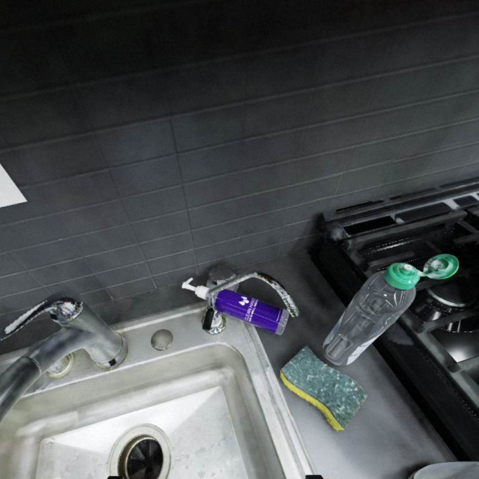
How far left/right, up/down and in/out from the fingertips is the purple bottle at (226, 300)?
A. right by 0.037 meters; up by 0.097 meters; forward by 0.328 meters
B. left by 0.037 meters; down by 0.097 meters; forward by 0.328 meters
C. left by 0.037 meters; up by 0.097 meters; forward by 0.328 meters
D. right by 0.037 meters; down by 0.097 meters; forward by 0.328 meters
A
Homework: in the wrist camera image, how far above or below the gripper axis is the clear dish soap bottle at (382, 293)?
A. up by 0.102 meters
B. down by 0.102 meters
A
Work out whether, in its camera frame, the gripper shifts up or down to point straight at the spot at pixel (129, 141).
A. down
B. up
B
whats the distance gripper tips -> the stove grate at (456, 374)
A. 0.178 meters
B. 0.374 meters
C. 0.788 meters
B
What lateral offset do the fingertips have to make up to be aligned with the clear dish soap bottle at (382, 293)?
A. right by 0.198 meters
B. left by 0.198 meters
A
How far left or right should I steer the arm to line up with the spot at pixel (460, 462)?
A. left by 0.293 meters
B. right by 0.293 meters
B
